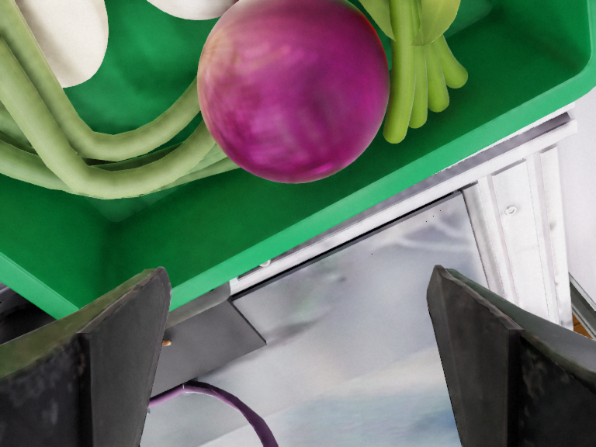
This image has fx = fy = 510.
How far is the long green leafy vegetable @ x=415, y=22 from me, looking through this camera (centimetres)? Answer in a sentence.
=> The long green leafy vegetable @ x=415, y=22 sits 15.9cm from the camera.
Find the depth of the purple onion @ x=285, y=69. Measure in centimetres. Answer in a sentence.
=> Along the camera's viewing axis, the purple onion @ x=285, y=69 is 14.8cm out.
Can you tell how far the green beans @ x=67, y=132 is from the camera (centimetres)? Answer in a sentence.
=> Along the camera's viewing axis, the green beans @ x=67, y=132 is 17.6cm out.
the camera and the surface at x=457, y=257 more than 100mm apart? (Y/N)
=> Y
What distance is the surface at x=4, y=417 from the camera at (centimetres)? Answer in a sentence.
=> The surface at x=4, y=417 lies at roughly 7.2cm from the camera.
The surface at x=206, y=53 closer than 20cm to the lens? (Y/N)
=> Y
